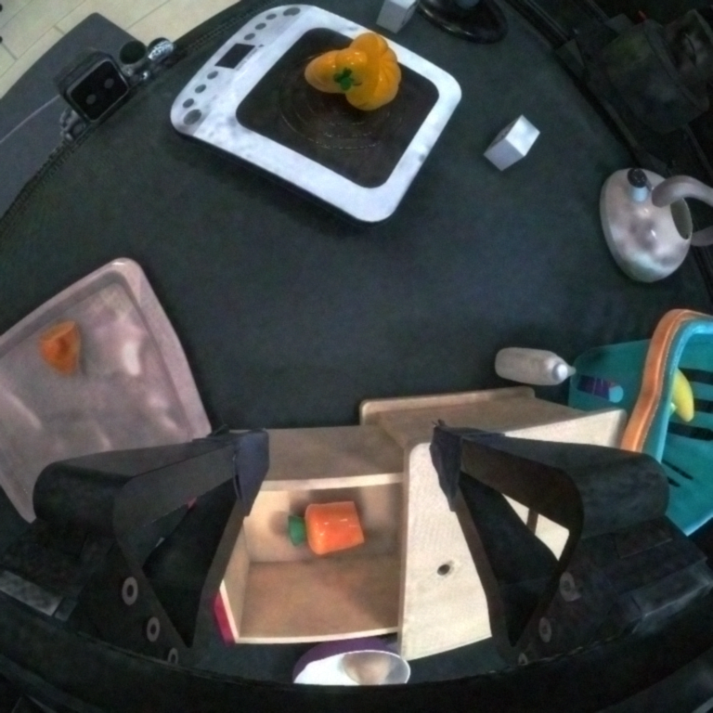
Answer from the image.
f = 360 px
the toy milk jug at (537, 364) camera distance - 9 inches.
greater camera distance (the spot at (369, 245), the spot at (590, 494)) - The spot at (369, 245).
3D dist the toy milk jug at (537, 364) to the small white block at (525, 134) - 7 inches.
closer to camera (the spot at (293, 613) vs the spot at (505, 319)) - The spot at (293, 613).
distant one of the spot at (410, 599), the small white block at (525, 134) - The small white block at (525, 134).
